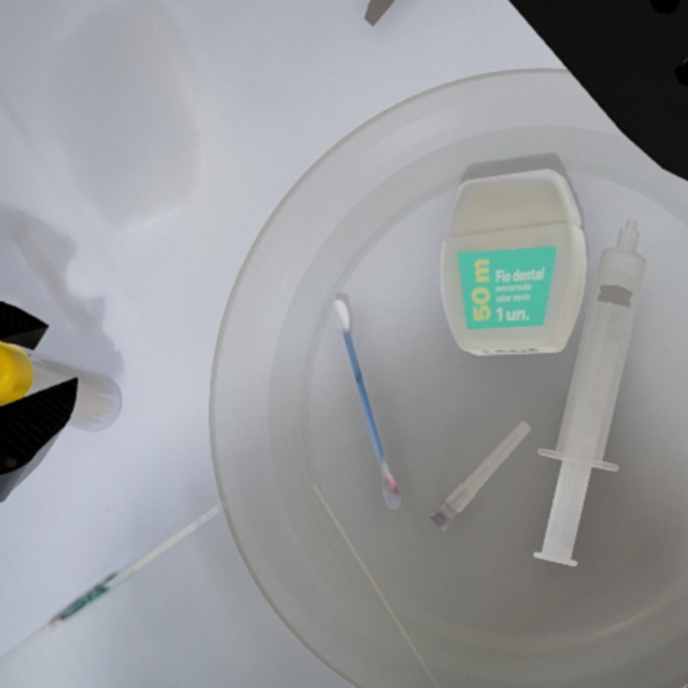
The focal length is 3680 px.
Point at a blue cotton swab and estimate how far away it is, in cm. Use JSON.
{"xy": [343, 325], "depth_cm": 133.6}
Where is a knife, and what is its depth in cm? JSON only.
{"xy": [381, 0], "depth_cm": 135.9}
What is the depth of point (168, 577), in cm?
135.7
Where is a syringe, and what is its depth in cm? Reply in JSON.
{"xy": [616, 291], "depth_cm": 129.4}
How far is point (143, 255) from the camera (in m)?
1.379
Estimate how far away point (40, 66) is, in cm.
140.3
